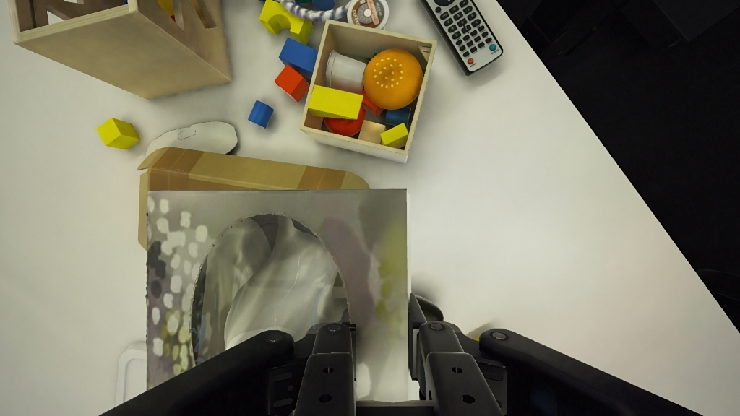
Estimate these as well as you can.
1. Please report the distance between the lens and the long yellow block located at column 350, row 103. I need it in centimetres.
Approximately 31 centimetres.
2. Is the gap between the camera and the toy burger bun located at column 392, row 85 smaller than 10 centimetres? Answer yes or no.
no
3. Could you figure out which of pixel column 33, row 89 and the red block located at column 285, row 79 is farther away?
Pixel column 33, row 89.
